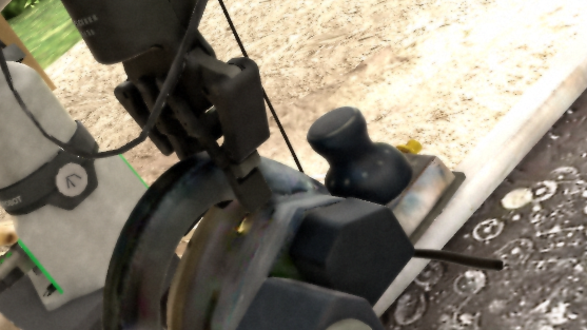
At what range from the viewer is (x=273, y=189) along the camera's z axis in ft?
1.67

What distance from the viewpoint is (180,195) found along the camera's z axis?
18.14 inches

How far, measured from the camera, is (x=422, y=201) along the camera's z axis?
1.849 feet

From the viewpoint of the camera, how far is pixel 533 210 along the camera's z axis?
58.0 centimetres

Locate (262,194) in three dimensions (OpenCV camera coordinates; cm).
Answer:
(-2.0, 1.9, 49.5)

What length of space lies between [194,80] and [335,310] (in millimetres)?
150

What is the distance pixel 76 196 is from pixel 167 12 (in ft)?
1.24

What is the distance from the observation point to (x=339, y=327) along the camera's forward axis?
430mm

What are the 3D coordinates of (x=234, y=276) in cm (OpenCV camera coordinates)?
(-3.9, 7.2, 49.6)

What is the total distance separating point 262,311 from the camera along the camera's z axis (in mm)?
455

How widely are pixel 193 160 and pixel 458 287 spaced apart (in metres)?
0.21

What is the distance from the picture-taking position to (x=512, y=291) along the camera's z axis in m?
0.53

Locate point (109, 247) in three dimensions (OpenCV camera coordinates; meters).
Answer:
(-0.189, 0.085, 0.772)

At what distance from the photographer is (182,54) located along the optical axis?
42.6 centimetres

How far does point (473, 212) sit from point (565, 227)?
0.244 feet

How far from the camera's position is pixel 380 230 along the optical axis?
48.3 centimetres

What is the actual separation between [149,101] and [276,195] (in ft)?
0.34
